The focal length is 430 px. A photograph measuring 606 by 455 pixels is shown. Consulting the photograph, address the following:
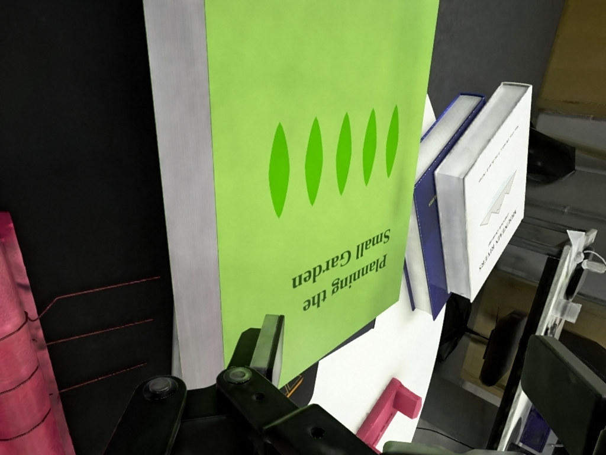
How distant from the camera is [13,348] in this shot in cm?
20.0

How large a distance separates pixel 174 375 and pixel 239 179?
0.191m

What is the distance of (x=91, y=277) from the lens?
24.9 cm

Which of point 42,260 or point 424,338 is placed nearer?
point 42,260

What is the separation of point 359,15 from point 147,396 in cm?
19.8

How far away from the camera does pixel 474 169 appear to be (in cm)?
46.7

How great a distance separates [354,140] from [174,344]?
18.9 cm

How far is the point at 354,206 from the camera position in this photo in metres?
0.265

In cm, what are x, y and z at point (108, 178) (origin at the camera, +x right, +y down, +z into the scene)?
(-10.8, -2.7, 23.9)

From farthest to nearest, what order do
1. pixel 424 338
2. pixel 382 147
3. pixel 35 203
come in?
pixel 424 338 > pixel 382 147 > pixel 35 203

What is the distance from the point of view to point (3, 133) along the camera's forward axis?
0.197m

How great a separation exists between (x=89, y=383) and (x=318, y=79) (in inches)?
8.94

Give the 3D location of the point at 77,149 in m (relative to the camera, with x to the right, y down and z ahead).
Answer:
(-0.117, -0.040, 0.222)

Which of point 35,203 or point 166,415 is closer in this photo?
point 166,415

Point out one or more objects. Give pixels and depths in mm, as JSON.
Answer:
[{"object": "pink half tube", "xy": [20, 363], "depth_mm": 204}, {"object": "pink bracket", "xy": [387, 410], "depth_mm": 652}, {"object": "white book", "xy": [492, 201], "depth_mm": 544}]

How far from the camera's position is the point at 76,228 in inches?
9.22

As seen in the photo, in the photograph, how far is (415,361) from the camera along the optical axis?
730 mm

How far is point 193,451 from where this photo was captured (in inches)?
4.03
